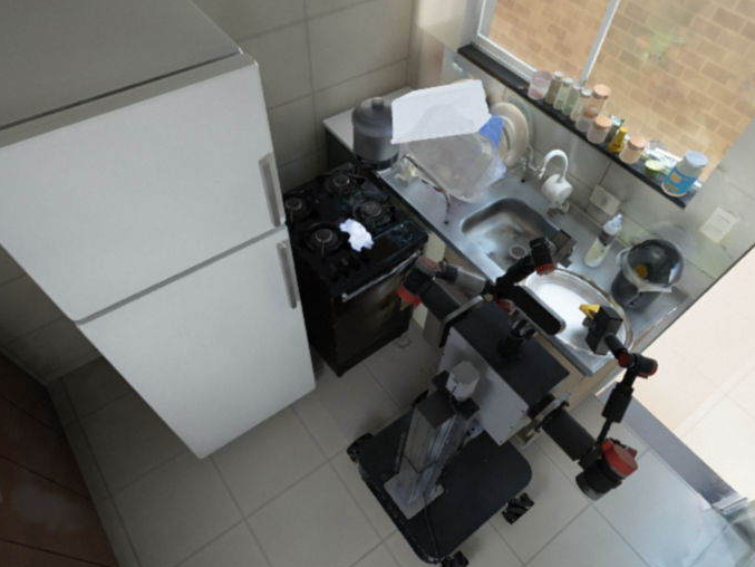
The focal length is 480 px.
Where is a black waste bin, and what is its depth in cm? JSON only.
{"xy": [626, 285], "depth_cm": 178.9}
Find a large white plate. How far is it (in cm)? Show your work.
Location: (521, 138)
Opposite edges: (503, 102), (519, 159)
Span in the image = sqrt((519 - 503)^2 + (159 - 102)^2) = 59 px
Physical span: about 24.4 cm
Depth = focal length * physical span / span in the image = 480 * 24.4 / 59 = 198.5 cm
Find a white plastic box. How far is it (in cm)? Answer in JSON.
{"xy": [445, 114], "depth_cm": 181.4}
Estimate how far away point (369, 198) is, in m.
2.111
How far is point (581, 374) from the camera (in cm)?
173.4
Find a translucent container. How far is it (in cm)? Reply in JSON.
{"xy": [471, 155], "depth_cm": 180.4}
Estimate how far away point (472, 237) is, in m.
2.175
